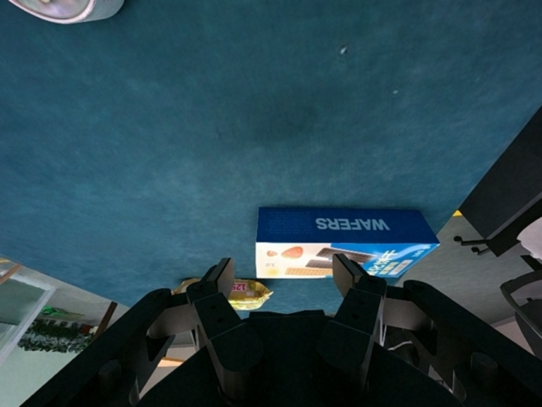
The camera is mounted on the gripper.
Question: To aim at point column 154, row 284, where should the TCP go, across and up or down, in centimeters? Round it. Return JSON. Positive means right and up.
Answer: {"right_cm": -27, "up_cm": -16}

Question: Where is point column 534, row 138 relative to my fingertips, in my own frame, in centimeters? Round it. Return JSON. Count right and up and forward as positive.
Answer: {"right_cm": 34, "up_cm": 12, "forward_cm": 13}

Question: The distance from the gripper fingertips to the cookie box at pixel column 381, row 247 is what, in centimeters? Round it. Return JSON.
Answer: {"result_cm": 14}

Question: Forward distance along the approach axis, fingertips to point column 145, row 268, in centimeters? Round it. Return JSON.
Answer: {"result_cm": 20}

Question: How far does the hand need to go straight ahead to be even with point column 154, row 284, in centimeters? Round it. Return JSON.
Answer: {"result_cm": 26}

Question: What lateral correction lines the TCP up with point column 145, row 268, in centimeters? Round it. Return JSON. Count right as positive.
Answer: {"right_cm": -26}

